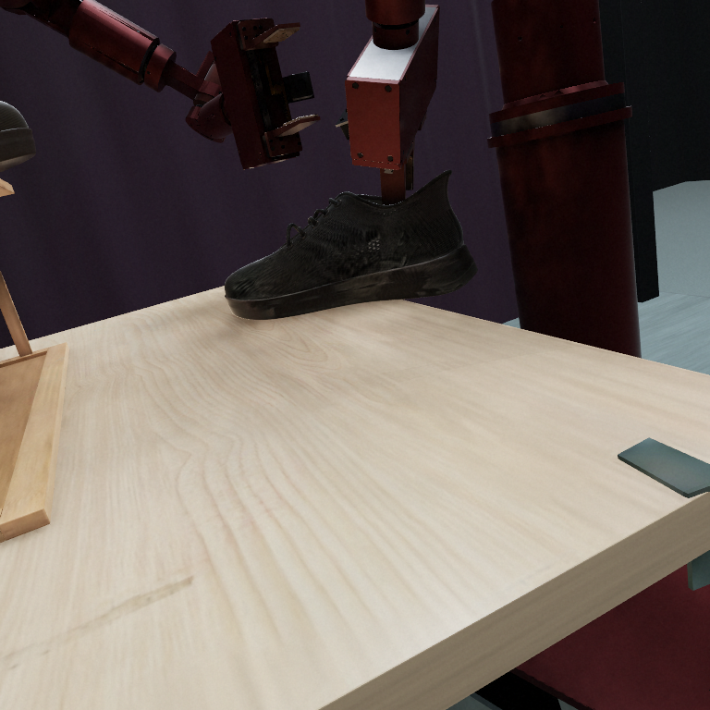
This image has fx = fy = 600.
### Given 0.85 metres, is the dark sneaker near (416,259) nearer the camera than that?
Yes.

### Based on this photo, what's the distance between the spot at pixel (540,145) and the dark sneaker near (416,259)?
About 0.171 metres.

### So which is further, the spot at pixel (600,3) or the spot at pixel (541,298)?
The spot at pixel (600,3).

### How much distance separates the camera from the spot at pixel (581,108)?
About 0.567 metres.

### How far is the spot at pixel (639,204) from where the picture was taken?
About 2.121 metres.

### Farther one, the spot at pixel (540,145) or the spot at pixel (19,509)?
The spot at pixel (540,145).

